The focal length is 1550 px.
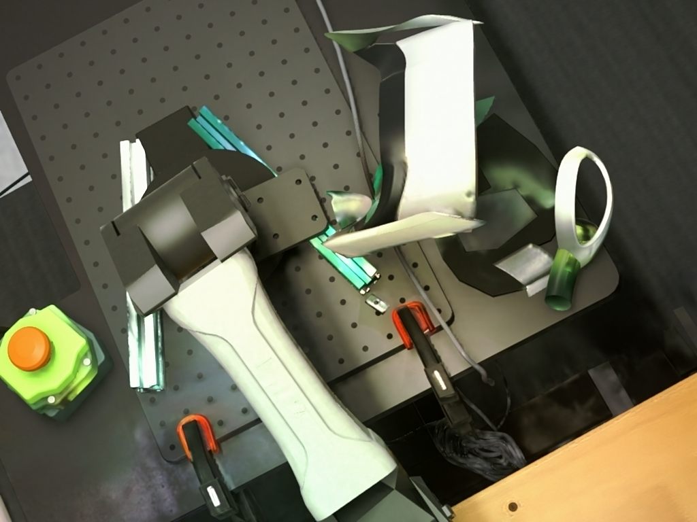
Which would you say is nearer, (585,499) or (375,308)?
(585,499)

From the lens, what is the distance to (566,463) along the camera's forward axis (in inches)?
53.67

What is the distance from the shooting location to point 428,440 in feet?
7.175

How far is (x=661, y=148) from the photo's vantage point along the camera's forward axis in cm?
233.3

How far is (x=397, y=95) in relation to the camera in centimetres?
129.1

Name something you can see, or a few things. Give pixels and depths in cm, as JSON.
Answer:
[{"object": "curved white band", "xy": [431, 69], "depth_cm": 127.7}, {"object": "stop button", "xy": [64, 361], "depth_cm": 143.8}]

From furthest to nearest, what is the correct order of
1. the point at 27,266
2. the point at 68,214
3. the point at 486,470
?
the point at 27,266
the point at 486,470
the point at 68,214

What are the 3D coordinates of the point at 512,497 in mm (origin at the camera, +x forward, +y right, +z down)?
(1364, 145, 208)

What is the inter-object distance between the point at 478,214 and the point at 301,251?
172 mm

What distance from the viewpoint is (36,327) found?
4.685 ft

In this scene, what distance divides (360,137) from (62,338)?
34.1 cm

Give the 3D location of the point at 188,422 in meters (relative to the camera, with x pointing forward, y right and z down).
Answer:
(1.437, -0.149, 0.150)

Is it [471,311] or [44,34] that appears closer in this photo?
[471,311]

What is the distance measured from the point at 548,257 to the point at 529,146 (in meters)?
0.114

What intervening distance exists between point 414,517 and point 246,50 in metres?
0.662

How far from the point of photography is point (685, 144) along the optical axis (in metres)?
2.327

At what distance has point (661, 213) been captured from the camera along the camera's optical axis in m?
2.303

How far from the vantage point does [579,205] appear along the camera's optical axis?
144.7 centimetres
